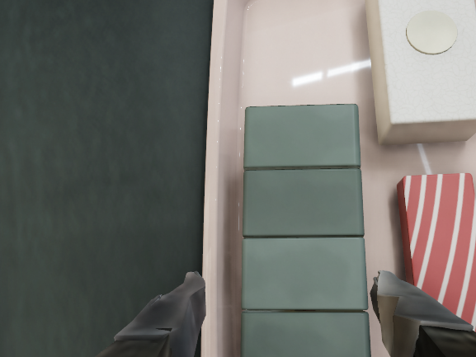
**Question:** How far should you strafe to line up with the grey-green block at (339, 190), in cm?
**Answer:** Roughly 1.6cm right for the grey-green block at (339, 190).

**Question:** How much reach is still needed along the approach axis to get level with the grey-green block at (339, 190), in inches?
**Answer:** Around 0.6in forward.

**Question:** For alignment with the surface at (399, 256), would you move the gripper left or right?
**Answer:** Right!

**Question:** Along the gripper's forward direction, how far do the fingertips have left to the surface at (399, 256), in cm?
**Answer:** It's 2.6cm.

